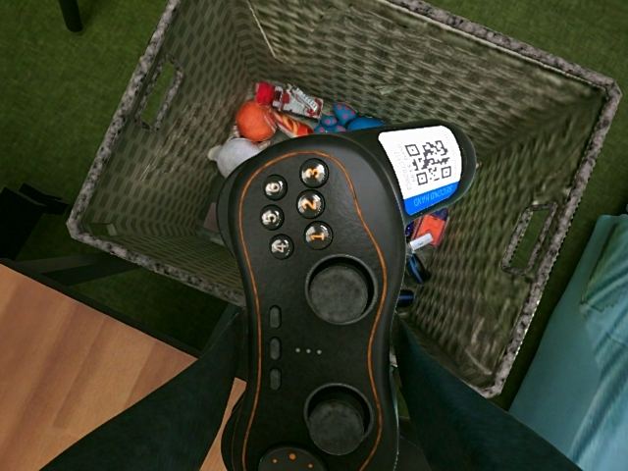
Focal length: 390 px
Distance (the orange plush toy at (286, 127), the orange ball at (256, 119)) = 66 millimeters
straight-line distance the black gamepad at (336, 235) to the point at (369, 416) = 60 millimeters
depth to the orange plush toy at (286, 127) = 682 millimeters
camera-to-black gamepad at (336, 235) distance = 120 millimeters
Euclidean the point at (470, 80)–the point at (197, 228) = 534 millimeters
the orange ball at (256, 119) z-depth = 709 millimeters
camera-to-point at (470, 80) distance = 524 millimeters
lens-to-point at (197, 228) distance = 763 millimeters
